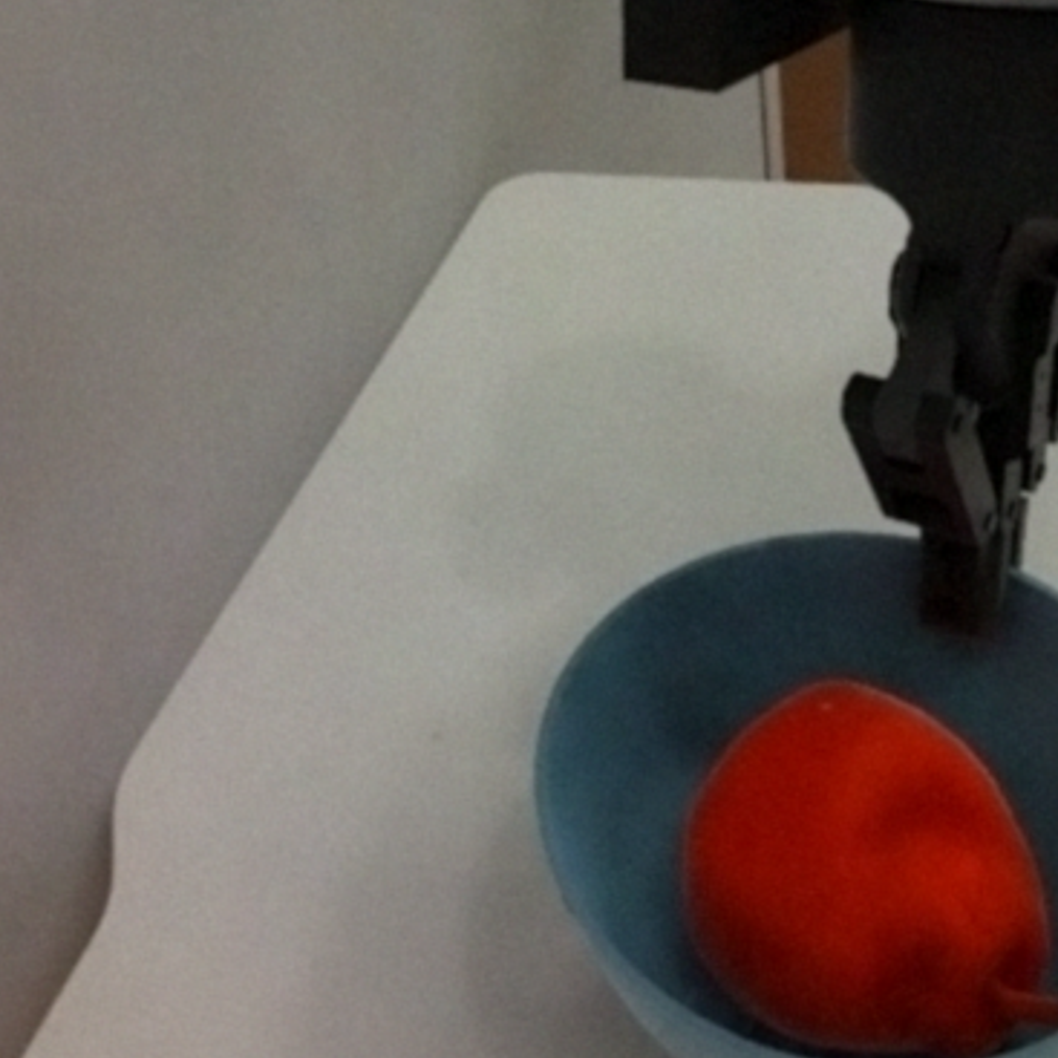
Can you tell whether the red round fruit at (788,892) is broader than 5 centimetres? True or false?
True
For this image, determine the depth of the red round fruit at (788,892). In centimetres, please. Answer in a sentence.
The camera sees the red round fruit at (788,892) at a depth of 33.9 centimetres.
